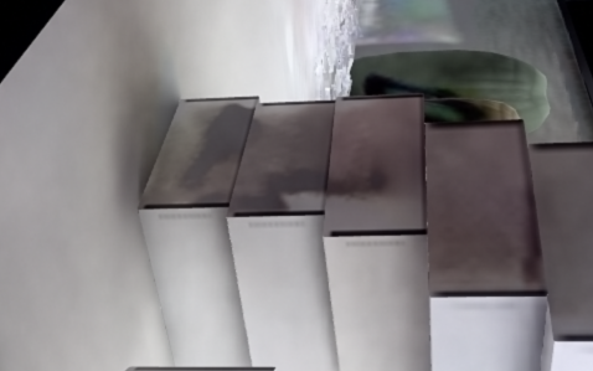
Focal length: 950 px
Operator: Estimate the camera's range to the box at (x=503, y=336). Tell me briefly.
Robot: The camera is 42.4 cm from the box at (x=503, y=336).
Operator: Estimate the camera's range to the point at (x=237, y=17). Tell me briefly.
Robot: The camera is 78.1 cm from the point at (x=237, y=17).
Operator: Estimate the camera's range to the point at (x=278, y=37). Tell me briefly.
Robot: The camera is 100.1 cm from the point at (x=278, y=37).
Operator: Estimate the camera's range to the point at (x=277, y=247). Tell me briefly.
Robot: The camera is 48.3 cm from the point at (x=277, y=247).
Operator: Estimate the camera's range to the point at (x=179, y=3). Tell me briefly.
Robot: The camera is 59.3 cm from the point at (x=179, y=3).
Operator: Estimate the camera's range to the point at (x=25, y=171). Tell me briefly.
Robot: The camera is 35.7 cm from the point at (x=25, y=171).
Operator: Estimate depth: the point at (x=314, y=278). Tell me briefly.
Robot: Roughly 49.2 cm.
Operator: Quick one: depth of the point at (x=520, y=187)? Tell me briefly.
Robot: Approximately 45.2 cm.
